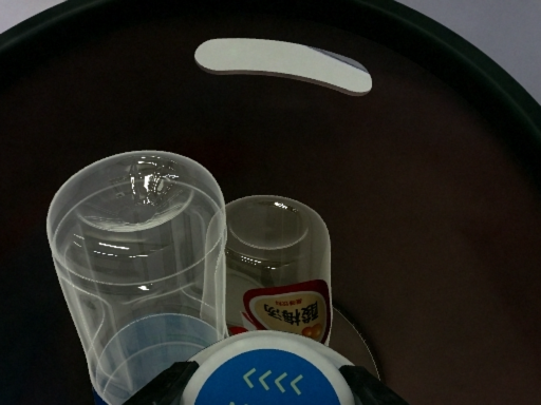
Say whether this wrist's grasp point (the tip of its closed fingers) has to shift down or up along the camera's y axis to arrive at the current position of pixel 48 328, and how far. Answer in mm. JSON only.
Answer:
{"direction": "down", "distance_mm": 26}

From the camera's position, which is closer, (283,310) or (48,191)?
(48,191)

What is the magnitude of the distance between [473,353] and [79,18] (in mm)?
179

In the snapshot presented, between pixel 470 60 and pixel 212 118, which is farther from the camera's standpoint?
pixel 212 118

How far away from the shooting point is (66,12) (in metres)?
0.172

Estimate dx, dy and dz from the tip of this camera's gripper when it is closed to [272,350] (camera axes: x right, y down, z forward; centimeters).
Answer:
(0.1, -0.4, -1.4)

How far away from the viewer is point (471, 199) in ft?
0.635

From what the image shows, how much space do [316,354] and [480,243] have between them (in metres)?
0.120

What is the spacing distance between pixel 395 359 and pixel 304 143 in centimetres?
15.2

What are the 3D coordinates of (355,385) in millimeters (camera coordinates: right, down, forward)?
(14, 31, 98)

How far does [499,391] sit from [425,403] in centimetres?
9.2

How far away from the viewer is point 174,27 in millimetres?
192

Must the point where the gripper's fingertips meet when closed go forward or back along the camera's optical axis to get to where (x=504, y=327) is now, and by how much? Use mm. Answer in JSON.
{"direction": "forward", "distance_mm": 77}

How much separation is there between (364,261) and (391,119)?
0.384ft

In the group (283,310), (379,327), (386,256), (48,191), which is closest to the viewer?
(48,191)

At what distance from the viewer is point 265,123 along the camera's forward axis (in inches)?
9.44

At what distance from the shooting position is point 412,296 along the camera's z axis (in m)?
0.275

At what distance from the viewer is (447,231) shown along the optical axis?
21.8 centimetres

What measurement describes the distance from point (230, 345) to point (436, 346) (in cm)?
18.4

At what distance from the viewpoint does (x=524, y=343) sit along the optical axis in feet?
0.570

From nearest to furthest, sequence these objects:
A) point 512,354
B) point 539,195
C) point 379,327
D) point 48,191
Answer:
point 539,195 < point 512,354 < point 48,191 < point 379,327

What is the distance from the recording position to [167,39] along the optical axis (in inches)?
7.72

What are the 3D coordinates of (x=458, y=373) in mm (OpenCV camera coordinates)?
(75, 69, 231)

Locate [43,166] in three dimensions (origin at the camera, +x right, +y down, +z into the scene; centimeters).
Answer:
(-8.3, -1.3, 21.1)

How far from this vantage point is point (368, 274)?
31.2cm

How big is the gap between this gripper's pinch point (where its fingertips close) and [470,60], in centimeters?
10.0

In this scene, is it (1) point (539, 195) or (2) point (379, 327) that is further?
(2) point (379, 327)
